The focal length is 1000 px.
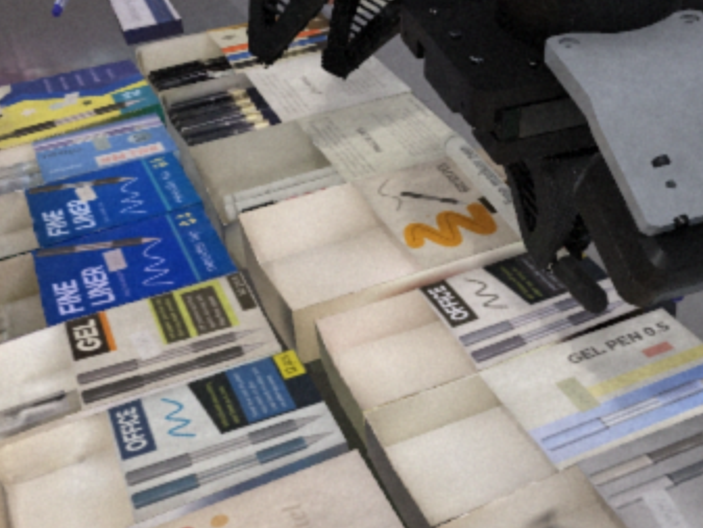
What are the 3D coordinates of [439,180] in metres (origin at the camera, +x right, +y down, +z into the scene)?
(0.050, -0.047, 0.562)

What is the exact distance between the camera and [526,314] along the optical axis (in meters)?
0.468

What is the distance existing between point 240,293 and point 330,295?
2.19 inches

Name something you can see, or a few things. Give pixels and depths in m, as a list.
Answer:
- blue pen display box [13, 228]: 0.631 m
- white pen display box [293, 268]: 0.566 m

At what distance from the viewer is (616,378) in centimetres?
42.5

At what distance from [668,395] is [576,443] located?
0.048 meters

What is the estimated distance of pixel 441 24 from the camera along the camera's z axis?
12.05 inches

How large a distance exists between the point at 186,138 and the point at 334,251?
160mm

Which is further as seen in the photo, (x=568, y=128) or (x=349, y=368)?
(x=349, y=368)

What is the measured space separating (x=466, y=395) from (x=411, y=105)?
26.7 centimetres

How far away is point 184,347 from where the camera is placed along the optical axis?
18.67 inches

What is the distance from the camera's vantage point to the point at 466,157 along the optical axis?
0.427 meters

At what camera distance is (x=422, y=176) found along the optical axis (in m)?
0.567

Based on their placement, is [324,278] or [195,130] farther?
[195,130]

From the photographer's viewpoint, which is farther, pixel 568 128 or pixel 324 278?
pixel 324 278

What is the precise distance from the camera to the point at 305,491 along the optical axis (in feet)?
1.307

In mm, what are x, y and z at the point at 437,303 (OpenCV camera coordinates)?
(41, 19, 482)

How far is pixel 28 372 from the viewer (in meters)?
0.506
